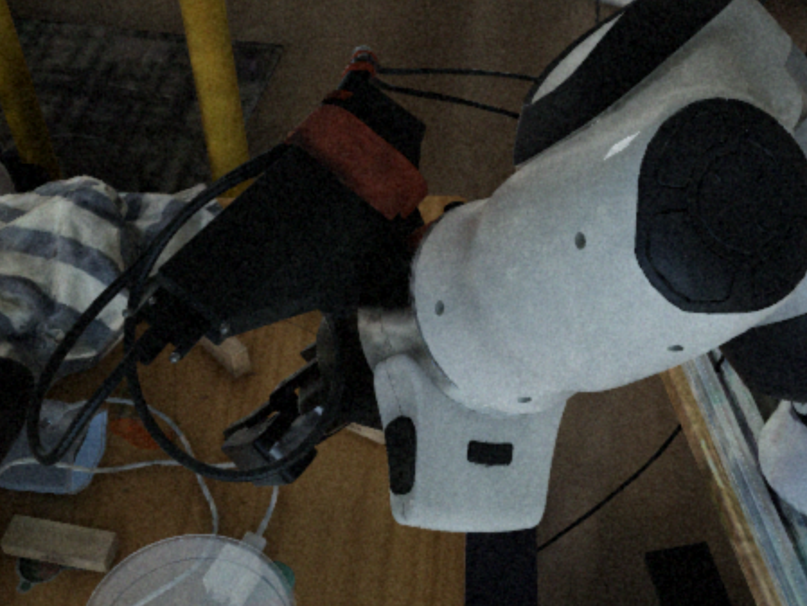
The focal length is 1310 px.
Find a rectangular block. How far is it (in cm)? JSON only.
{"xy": [63, 540], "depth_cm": 87.0}
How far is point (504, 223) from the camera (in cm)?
45.1
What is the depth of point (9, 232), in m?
0.99
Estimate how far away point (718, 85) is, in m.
0.43
